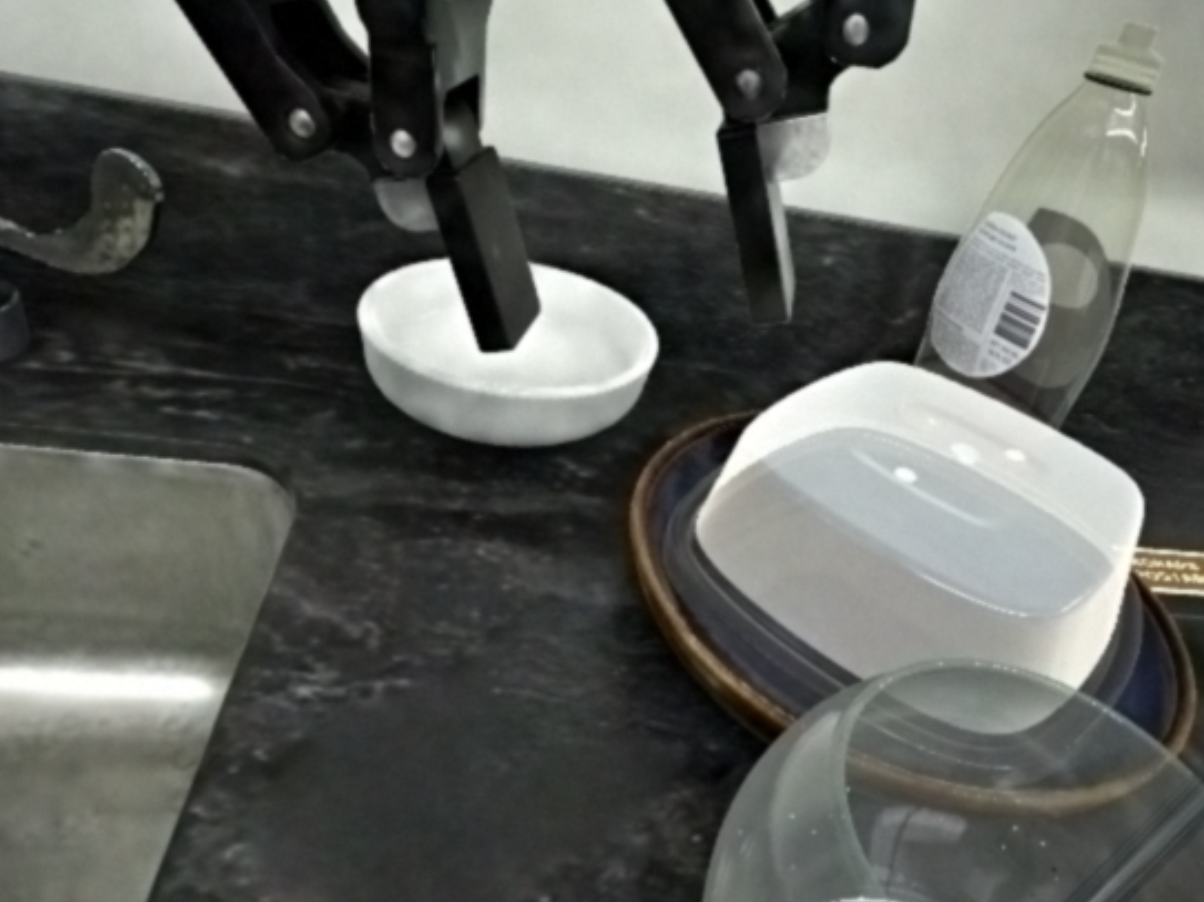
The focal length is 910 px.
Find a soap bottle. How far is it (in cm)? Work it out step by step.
Pixel: (992, 315)
Endpoints: (981, 206), (1128, 271)
Size in pixels = sqrt((1128 - 981)**2 + (271 - 206)**2) = 161 px
Real size ~ 7.9 cm
Depth = focal length * real size / size in pixels = 910 * 7.9 / 161 = 44.7 cm
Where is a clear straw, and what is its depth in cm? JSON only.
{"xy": [1191, 798], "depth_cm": 18.8}
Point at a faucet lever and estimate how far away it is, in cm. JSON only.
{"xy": [127, 233], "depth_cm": 35.9}
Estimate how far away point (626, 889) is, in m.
0.254
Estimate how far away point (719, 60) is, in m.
0.147
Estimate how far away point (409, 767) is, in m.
0.272
